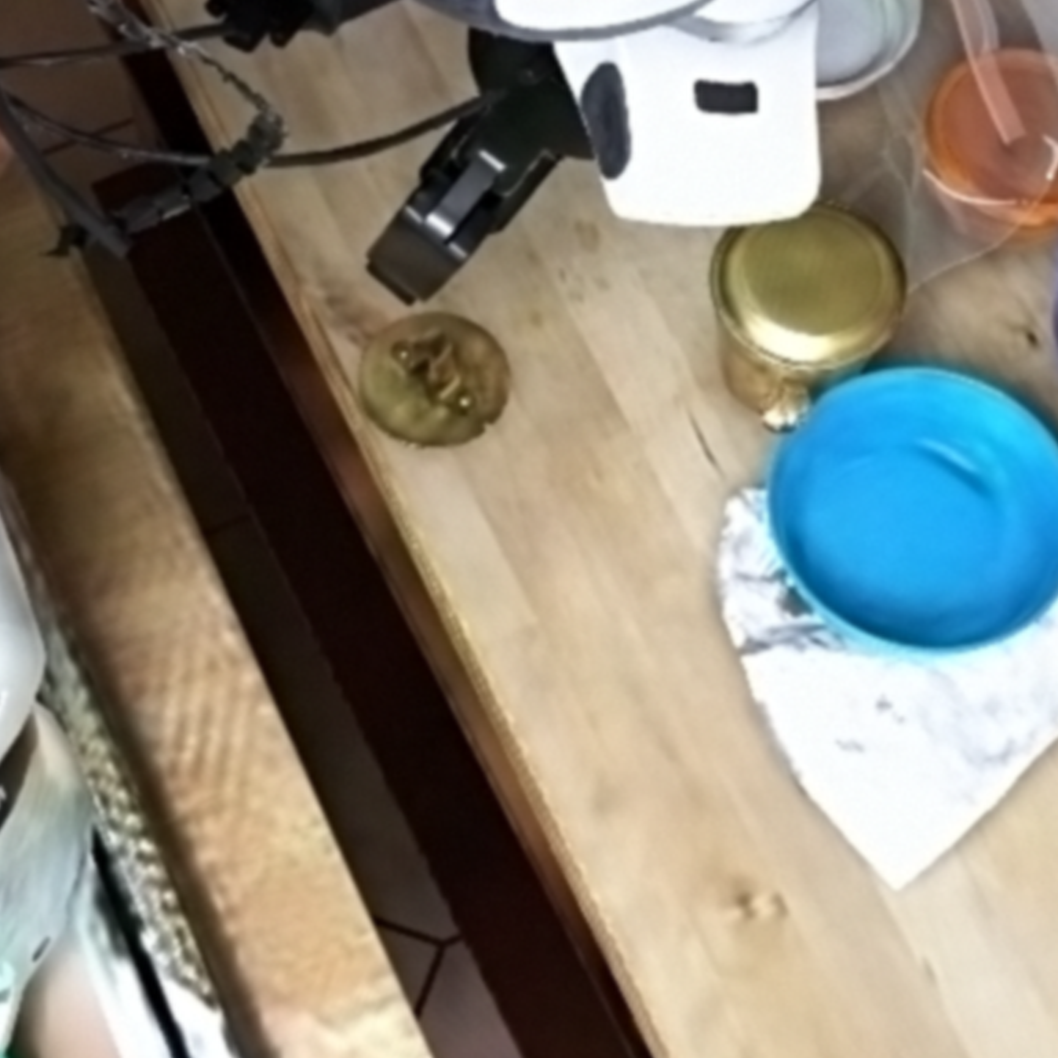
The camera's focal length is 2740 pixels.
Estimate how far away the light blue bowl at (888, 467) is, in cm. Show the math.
Real size ≈ 11.1 cm
Edge pixels: (857, 377), (991, 644)
Size in the image = √((991 − 857)² + (644 − 377)²) = 299 px
Distance from the camera = focal length × real size ÷ size in the image = 2740 × 11.1 ÷ 299 = 101.7 cm
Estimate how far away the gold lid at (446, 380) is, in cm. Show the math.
Real size ≈ 5.9 cm
Edge pixels: (358, 380), (509, 380)
Size in the image = 509 − 358 = 151 px
Distance from the camera = focal length × real size ÷ size in the image = 2740 × 5.9 ÷ 151 = 107.1 cm
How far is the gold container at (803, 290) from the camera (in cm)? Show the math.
Real size ≈ 8.4 cm
Edge pixels: (719, 375), (874, 220)
Size in the image = √((874 − 719)² + (375 − 220)²) = 219 px
Distance from the camera = focal length × real size ÷ size in the image = 2740 × 8.4 ÷ 219 = 105.1 cm
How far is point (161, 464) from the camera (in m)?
1.096
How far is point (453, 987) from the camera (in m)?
1.879
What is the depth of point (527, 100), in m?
0.862
